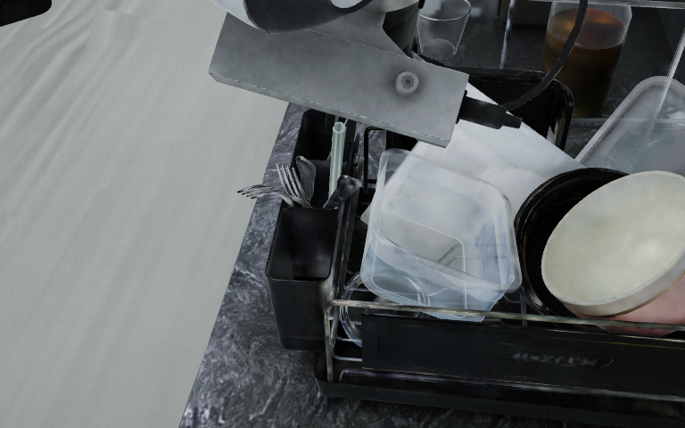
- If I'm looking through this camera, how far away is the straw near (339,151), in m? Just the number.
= 0.602
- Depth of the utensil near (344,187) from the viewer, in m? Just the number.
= 0.653
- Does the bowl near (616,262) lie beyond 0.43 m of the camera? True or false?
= True
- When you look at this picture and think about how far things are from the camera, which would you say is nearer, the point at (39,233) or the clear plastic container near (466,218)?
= clear plastic container near (466,218)
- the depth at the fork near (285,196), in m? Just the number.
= 0.713
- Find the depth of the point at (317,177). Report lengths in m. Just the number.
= 0.791
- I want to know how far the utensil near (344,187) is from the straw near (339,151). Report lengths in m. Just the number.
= 0.058
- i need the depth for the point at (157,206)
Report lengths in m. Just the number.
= 2.222
